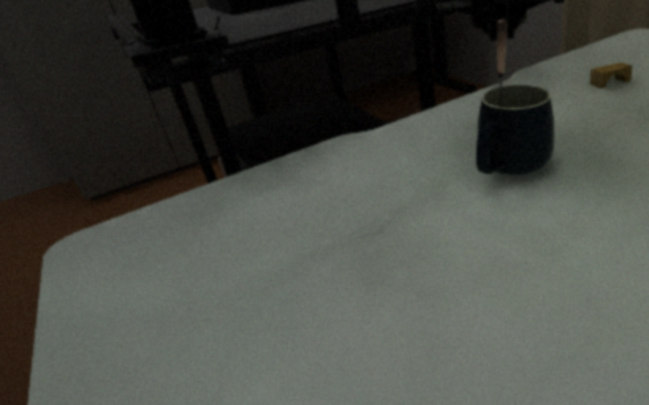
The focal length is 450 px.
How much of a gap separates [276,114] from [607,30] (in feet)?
3.425

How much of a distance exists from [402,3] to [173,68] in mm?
467

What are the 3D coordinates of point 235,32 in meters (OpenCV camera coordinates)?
(-0.158, -0.337, 0.897)

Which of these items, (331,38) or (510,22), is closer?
(510,22)

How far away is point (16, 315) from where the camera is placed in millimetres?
1819

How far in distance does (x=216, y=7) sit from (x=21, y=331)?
4.192ft

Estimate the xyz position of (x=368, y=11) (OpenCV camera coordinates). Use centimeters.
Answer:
(9.9, -38.5, 86.7)

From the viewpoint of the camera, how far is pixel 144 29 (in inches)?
25.09

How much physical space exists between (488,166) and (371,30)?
49.7 centimetres

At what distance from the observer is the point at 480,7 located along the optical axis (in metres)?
0.472

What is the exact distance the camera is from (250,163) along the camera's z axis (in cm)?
121.5

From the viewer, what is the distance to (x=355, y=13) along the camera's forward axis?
2.621ft

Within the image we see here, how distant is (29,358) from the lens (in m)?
1.608

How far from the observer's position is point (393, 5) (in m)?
0.886

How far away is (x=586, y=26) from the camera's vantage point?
1187 mm
